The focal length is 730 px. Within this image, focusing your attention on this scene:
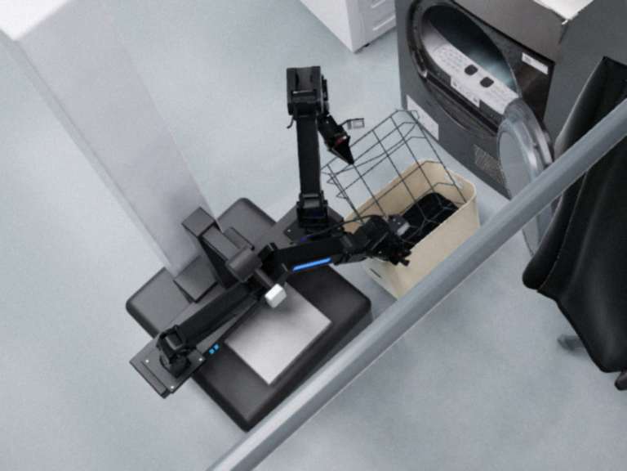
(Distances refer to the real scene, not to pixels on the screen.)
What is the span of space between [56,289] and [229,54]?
3.690 ft

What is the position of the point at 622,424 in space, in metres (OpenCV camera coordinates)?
(0.848, 0.519, 1.993)

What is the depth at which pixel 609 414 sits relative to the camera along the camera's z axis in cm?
201.0

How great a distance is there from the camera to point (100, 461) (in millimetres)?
2158

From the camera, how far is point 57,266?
251.5 centimetres

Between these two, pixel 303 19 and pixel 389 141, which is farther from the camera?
pixel 303 19

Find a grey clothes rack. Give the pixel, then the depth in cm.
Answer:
(521, 216), 72.7 cm

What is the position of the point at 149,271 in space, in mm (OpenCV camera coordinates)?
(-552, 123, 2449)

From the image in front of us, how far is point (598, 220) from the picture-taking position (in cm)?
134.4

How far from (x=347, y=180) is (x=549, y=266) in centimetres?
98.4

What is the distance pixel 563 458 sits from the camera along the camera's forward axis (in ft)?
6.475

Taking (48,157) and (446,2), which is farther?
(48,157)

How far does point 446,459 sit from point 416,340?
1.170 ft

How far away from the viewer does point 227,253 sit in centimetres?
162.2

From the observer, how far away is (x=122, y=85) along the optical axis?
1426mm

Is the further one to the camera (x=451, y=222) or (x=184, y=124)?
(x=184, y=124)

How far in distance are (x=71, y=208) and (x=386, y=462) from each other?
143.4 cm

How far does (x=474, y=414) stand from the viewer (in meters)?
2.065
